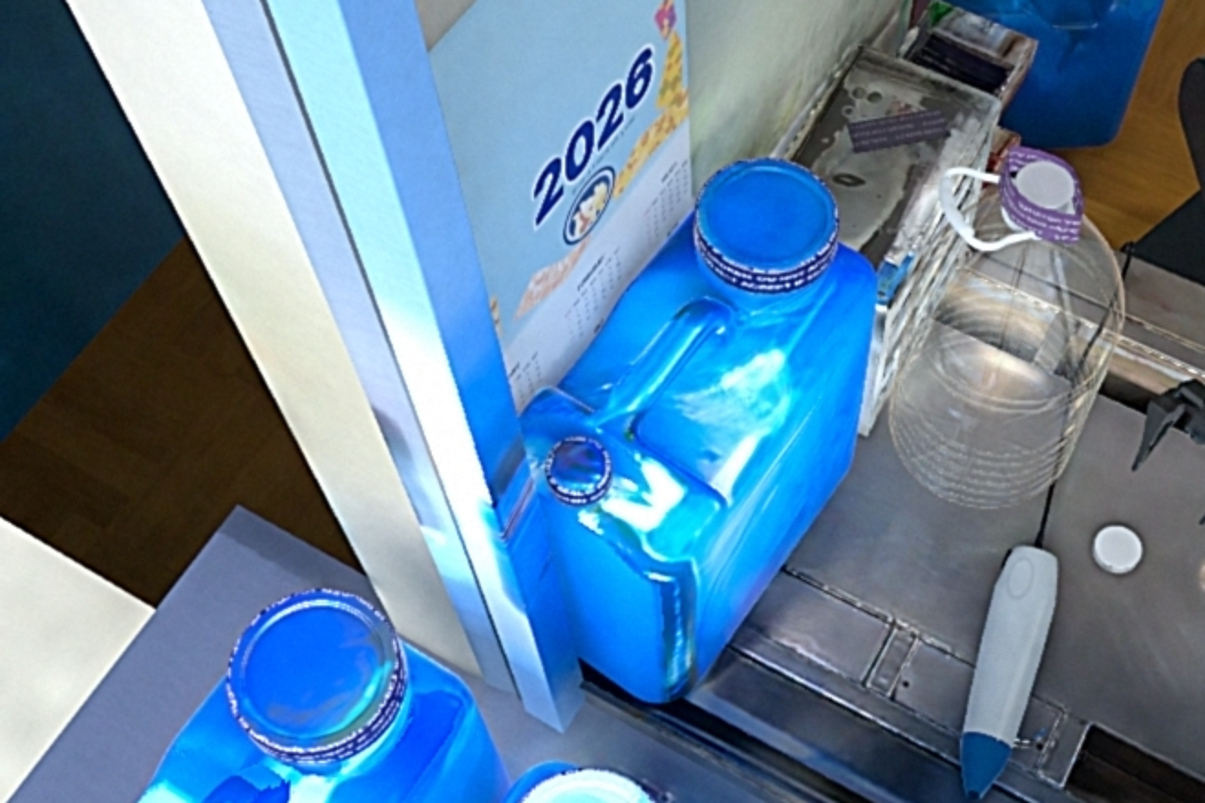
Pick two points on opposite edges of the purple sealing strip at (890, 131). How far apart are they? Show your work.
Physical size: about 9.6 cm
Edges: (850, 138), (946, 122)
Size in the image = sqrt((946 - 850)^2 + (138 - 122)^2) = 97 px
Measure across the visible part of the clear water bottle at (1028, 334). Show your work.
Physical size: about 18.0 cm
Edges: (908, 303), (1111, 356)
Size in the image = sqrt((1111 - 908)^2 + (356 - 303)^2) = 210 px
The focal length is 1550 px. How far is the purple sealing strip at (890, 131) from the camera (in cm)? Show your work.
Depth = focal length * physical size / size in the image = 1550 * 9.6 / 97 = 153.4 cm
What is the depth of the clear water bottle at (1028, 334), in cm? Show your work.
Depth = focal length * physical size / size in the image = 1550 * 18.0 / 210 = 132.9 cm
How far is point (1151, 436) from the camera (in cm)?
146.3
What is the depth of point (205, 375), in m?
2.431
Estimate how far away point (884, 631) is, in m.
1.500
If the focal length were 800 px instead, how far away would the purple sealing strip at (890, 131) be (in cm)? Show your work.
Depth = focal length * physical size / size in the image = 800 * 9.6 / 97 = 79.2 cm
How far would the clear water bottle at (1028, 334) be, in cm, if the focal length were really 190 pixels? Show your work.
Depth = focal length * physical size / size in the image = 190 * 18.0 / 210 = 16.3 cm
